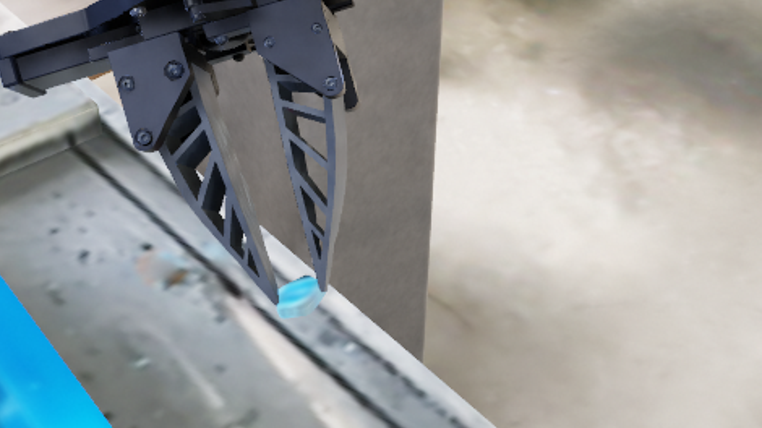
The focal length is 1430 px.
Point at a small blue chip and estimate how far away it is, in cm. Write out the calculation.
Pixel: (294, 305)
Endpoints: (277, 309), (319, 288)
Apparent span = √((319 − 277)² + (309 − 288)²) = 47 px
Actual span ≈ 1.5 cm
Depth = focal length × actual span ÷ apparent span = 1430 × 1.5 ÷ 47 = 45.6 cm
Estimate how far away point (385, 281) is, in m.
0.864
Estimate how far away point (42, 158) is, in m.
0.642
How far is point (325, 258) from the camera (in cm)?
45.4
